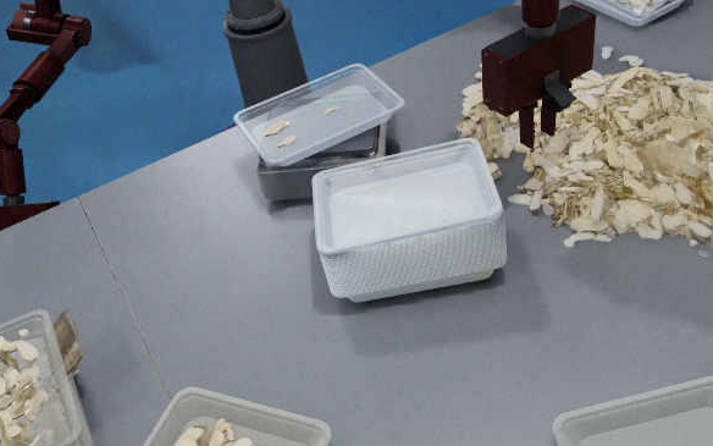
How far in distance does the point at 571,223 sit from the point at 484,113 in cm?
27.3

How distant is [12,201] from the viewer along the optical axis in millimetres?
1470

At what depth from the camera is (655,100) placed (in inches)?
43.70

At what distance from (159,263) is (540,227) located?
56.4 centimetres

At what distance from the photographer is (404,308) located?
102.7 centimetres

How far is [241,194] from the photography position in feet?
4.112

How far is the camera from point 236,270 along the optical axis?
113.0cm

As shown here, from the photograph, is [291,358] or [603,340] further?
[291,358]

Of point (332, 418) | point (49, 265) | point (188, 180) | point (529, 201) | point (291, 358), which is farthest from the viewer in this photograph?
point (188, 180)

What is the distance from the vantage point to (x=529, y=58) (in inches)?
36.60

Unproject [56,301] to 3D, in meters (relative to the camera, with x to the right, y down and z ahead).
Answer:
(-0.434, 0.111, 1.145)

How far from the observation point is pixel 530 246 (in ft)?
3.508

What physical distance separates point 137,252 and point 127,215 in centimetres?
9.6

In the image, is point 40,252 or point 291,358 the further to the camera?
point 40,252

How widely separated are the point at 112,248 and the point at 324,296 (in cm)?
36.6

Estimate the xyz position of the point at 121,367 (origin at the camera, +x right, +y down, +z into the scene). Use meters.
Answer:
(-0.306, 0.186, 1.036)

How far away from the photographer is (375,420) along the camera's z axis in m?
0.915

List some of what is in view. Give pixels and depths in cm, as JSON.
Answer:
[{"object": "filled clear tray", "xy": [12, 402], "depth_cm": 90.3}, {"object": "partly filled tray", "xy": [288, 434], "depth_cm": 91.3}]
